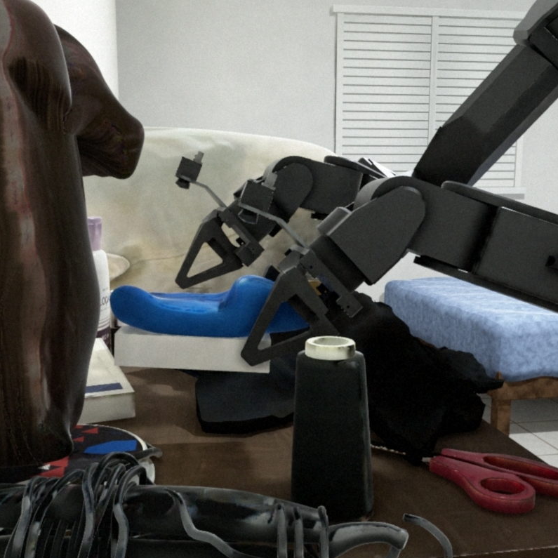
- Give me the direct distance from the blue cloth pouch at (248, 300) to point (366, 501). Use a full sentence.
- The straight-line distance between the blue cloth pouch at (248, 300) and point (366, 501) is 192 mm.
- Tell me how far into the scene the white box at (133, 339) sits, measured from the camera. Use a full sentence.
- In camera coordinates, the white box at (133, 339) has a depth of 548 mm.
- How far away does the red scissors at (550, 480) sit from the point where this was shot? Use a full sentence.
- The range from the camera to the red scissors at (550, 480) is 482 mm.
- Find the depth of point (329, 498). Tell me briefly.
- The depth at point (329, 498) is 426 mm.
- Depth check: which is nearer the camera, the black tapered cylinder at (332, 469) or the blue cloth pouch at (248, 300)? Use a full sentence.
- Out of the black tapered cylinder at (332, 469) and the blue cloth pouch at (248, 300), closest to the camera is the black tapered cylinder.
